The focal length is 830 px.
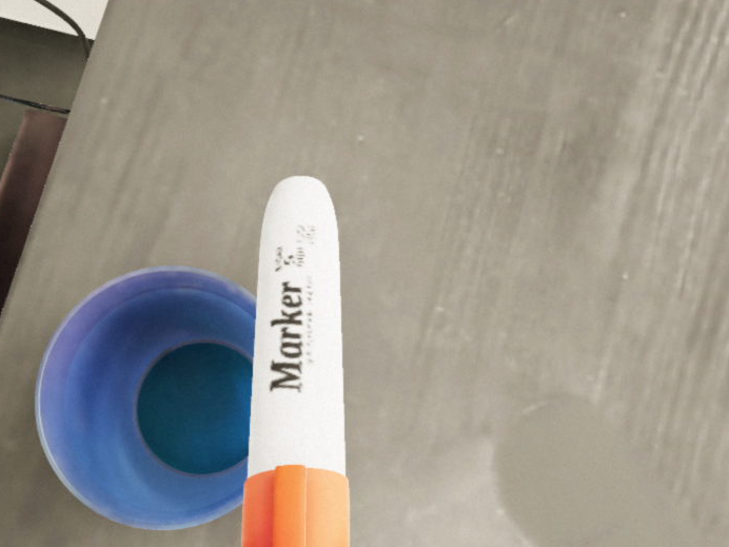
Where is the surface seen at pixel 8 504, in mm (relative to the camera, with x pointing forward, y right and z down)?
(302, -133, 86)

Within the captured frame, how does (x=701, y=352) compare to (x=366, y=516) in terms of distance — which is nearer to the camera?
(x=366, y=516)

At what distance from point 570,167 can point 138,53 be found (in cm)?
18.1

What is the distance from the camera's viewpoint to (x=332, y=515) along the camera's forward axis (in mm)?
168

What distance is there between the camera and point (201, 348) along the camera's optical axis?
315 mm

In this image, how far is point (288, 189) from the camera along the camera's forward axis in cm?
22.1

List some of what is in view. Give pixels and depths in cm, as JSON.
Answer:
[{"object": "marker", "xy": [289, 344], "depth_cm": 19.1}]

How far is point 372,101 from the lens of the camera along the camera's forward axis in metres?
0.343

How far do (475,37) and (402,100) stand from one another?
0.041 m

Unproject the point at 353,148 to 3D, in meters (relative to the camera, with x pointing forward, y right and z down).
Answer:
(0.338, -0.005, -0.050)

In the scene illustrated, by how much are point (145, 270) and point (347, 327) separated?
0.103 metres

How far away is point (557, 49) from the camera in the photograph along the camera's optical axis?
352mm

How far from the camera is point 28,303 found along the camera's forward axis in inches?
12.50

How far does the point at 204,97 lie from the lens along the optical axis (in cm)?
33.9

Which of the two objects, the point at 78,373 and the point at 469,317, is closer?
the point at 78,373

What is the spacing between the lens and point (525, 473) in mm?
316

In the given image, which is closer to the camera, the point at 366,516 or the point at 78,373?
the point at 78,373

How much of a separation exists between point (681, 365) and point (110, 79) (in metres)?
0.253
